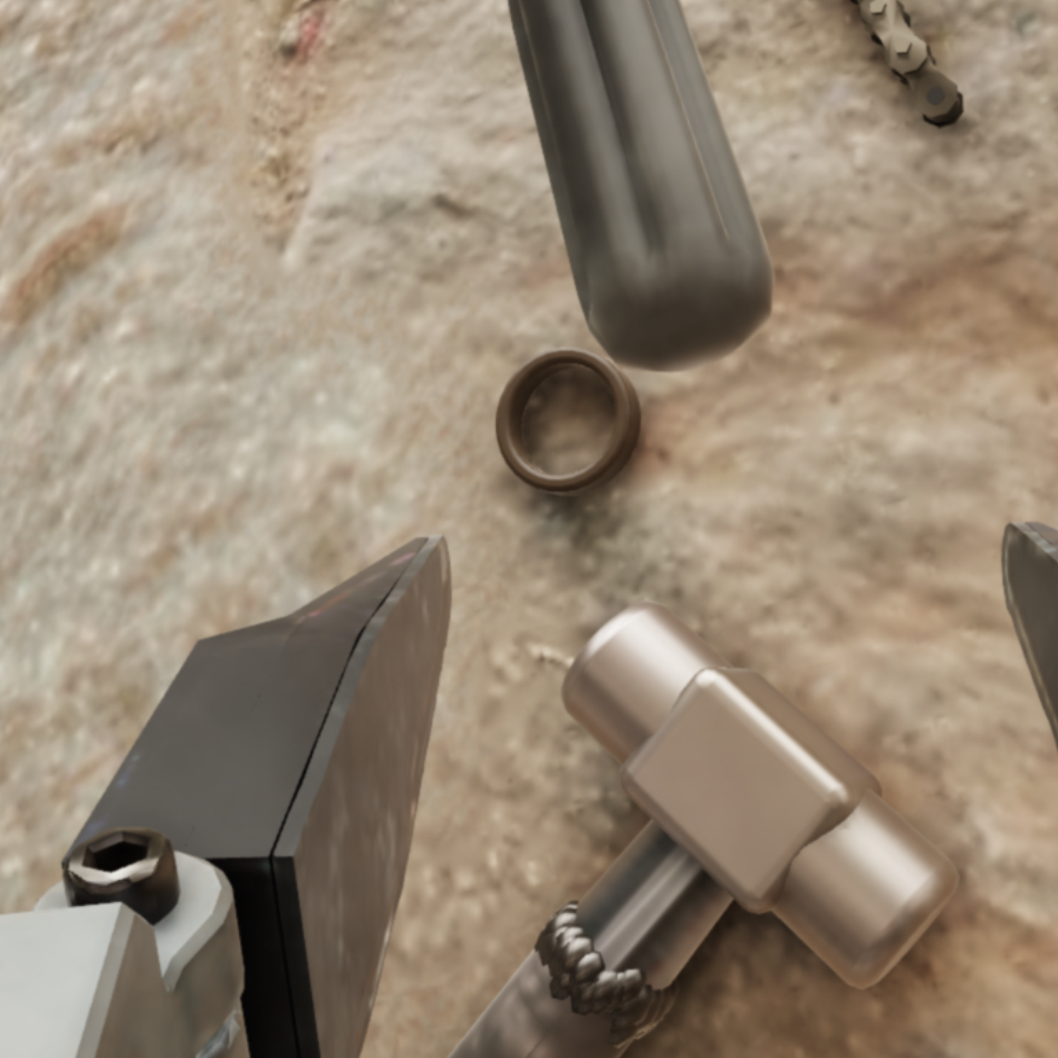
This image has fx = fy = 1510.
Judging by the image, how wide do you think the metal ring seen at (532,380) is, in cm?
approximately 3.2 centimetres
